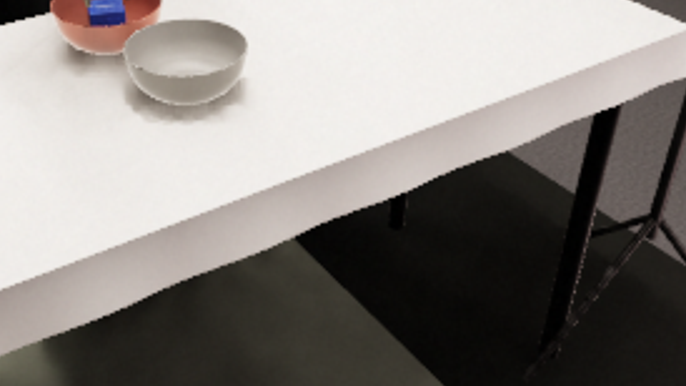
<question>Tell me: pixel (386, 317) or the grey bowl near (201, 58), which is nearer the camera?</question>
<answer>The grey bowl near (201, 58).</answer>
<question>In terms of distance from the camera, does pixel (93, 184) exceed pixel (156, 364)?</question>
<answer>No.</answer>
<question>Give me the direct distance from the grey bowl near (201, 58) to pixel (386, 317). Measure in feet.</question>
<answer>Around 2.9 feet.</answer>
